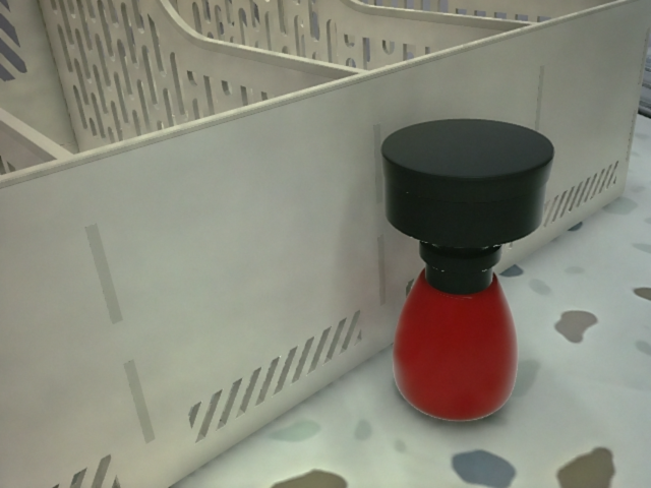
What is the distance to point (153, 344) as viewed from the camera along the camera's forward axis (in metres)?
0.141

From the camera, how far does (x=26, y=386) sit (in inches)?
4.88

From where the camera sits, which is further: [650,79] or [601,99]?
[650,79]

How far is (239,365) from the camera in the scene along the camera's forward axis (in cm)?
16.1

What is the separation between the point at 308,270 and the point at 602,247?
145 millimetres

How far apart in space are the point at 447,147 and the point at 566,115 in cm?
10.9

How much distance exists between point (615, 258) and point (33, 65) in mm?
308

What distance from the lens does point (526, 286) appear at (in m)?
0.230

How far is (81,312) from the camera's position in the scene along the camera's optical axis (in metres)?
0.127

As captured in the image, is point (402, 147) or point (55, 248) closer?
point (55, 248)

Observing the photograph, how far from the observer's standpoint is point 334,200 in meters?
0.165

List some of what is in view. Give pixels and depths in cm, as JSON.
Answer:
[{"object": "red handled stamp", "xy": [441, 331], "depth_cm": 16.0}]

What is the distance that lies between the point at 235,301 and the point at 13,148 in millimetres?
63

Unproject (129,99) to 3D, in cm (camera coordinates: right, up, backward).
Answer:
(-9.0, 6.7, -28.4)

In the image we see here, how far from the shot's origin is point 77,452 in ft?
0.448

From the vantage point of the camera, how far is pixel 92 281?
0.126m

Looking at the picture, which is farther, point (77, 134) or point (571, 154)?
point (77, 134)

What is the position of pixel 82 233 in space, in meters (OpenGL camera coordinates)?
(-0.048, 0.002, -0.122)
